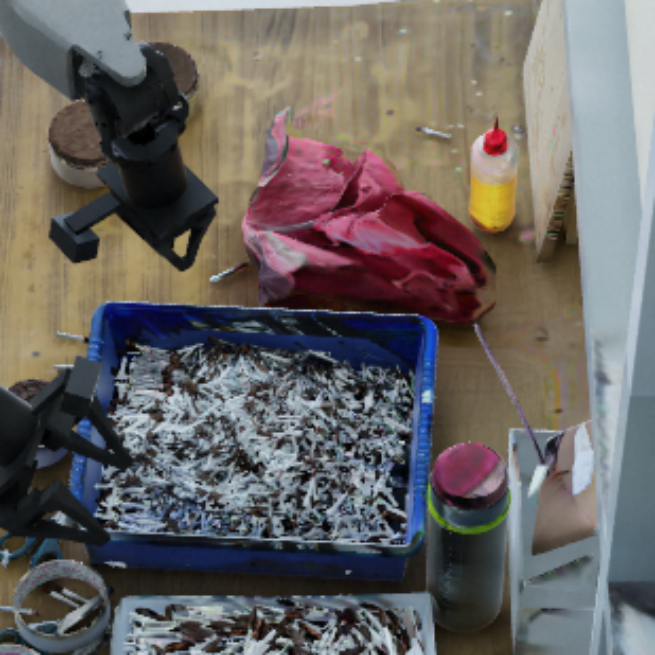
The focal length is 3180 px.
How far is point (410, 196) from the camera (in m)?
2.91
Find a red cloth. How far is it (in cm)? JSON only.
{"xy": [346, 229], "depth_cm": 293.3}
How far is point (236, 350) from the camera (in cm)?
291.3
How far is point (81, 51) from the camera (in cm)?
269.8
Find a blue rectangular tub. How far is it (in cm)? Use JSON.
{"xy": [289, 558], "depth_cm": 279.5}
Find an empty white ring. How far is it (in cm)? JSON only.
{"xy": [34, 639], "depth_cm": 277.1}
